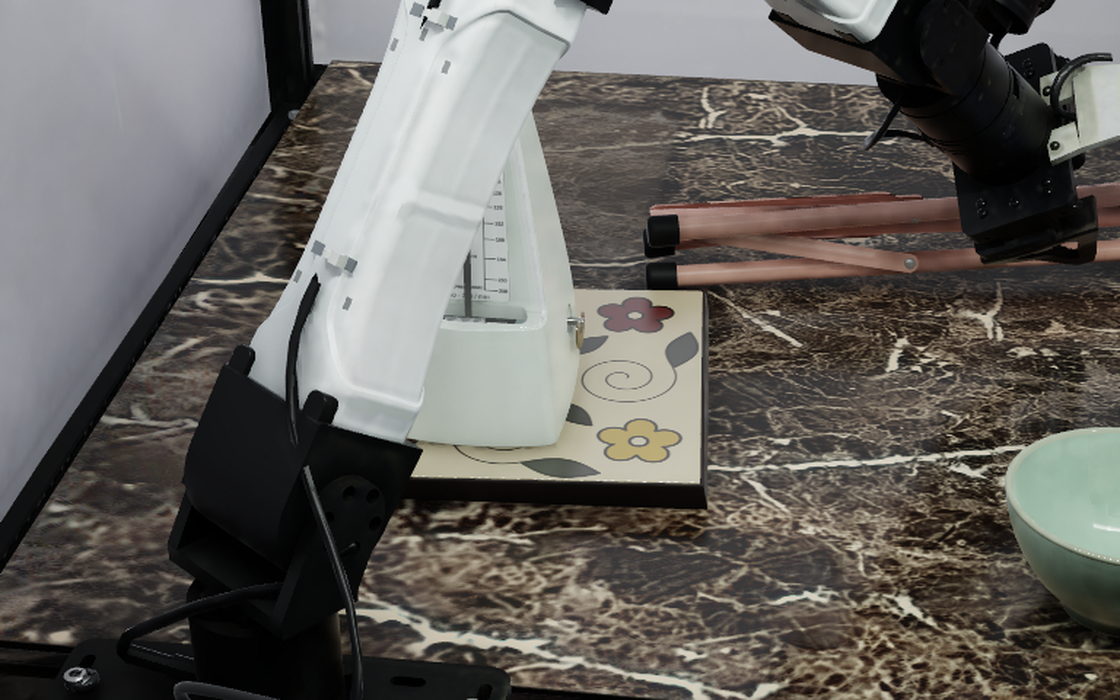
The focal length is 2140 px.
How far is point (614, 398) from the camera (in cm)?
113.3
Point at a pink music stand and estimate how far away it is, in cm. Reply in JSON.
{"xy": [788, 231], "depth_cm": 124.5}
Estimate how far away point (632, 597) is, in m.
1.010
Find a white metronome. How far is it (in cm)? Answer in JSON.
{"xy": [514, 378], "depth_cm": 107.8}
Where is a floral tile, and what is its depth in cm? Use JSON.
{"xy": [613, 413], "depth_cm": 112.1}
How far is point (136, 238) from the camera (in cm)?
133.7
